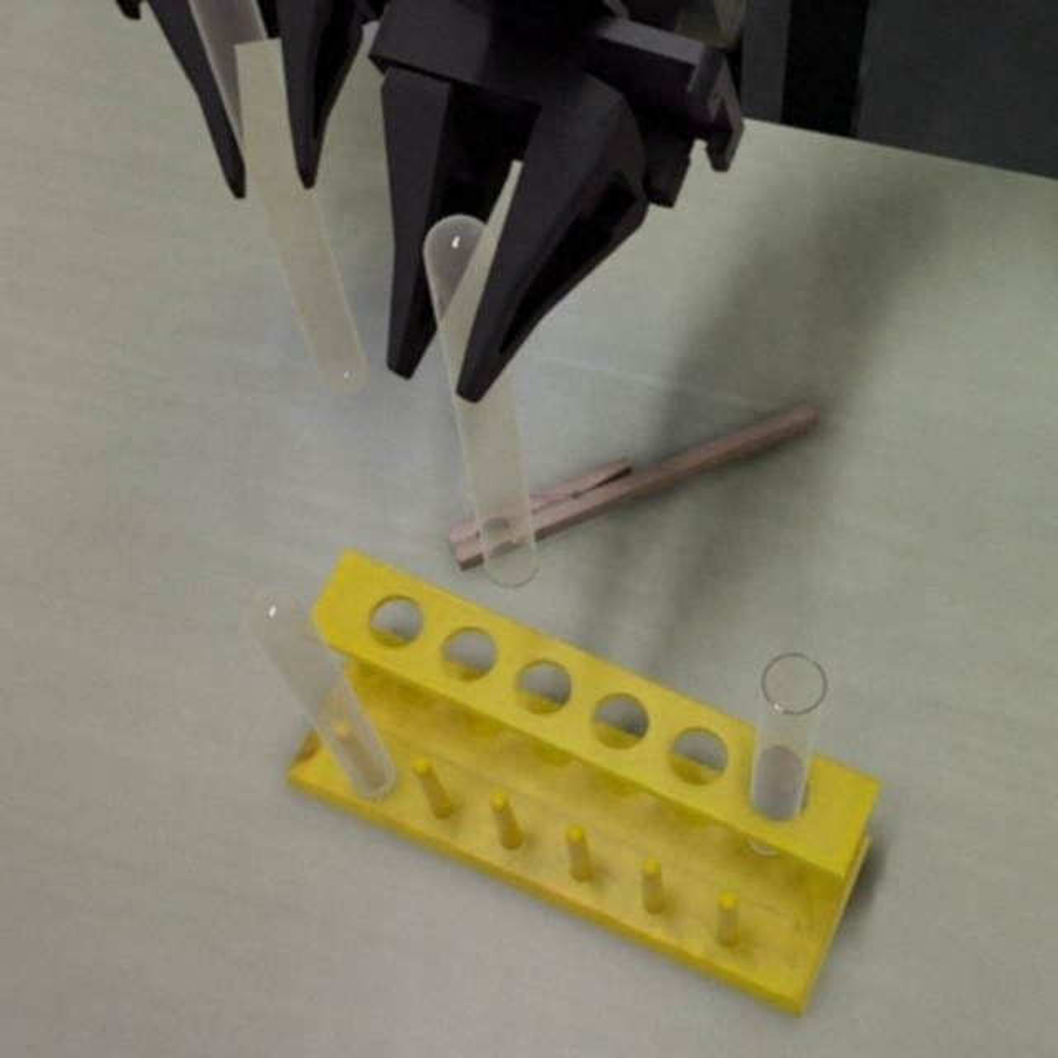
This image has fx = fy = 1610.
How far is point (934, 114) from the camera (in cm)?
139.2
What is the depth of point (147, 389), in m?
0.796
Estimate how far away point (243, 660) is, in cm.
73.4
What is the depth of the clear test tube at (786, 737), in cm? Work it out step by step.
True span ≈ 1.9 cm
Endpoints: (757, 734), (814, 740)
Apparent span = √((814 - 757)² + (740 - 734)²) = 57 px
Distance = focal length × true span / apparent span = 1610 × 1.9 / 57 = 53.7 cm
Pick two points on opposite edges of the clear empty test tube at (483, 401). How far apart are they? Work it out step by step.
True span ≈ 1.9 cm
Endpoints: (454, 406), (515, 397)
Apparent span = √((515 - 454)² + (406 - 397)²) = 62 px
